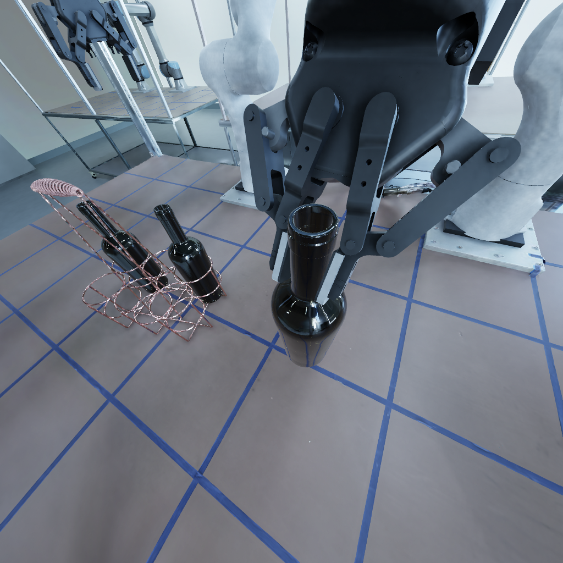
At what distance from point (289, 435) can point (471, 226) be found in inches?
26.29

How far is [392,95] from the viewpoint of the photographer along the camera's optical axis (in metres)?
0.079

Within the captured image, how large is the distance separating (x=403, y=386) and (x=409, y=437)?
0.248 ft

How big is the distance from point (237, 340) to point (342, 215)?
530 mm

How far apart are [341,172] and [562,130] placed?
0.574m

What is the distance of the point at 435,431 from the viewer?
0.328 meters

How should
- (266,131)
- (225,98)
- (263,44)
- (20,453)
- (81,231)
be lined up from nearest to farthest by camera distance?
(266,131) < (20,453) < (263,44) < (225,98) < (81,231)

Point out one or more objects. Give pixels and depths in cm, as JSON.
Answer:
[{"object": "copper wire wine basket", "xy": [58, 190], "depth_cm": 26.8}, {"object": "black wine bottle", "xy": [198, 260], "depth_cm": 41.1}]

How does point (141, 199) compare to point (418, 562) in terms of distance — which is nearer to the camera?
point (418, 562)

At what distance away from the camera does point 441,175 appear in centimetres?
9.0

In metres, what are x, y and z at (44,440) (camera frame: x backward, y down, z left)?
(-0.376, 0.299, 0.446)

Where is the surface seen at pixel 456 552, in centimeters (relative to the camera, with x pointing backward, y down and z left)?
(-25.6, 34.7, -22.4)

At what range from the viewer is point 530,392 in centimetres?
34.6

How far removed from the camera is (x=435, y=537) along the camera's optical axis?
0.866 ft

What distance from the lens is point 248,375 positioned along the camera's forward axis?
40.8 centimetres

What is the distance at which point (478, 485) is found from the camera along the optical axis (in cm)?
28.8

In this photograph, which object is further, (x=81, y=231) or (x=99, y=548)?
(x=81, y=231)

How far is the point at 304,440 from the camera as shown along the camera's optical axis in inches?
13.29
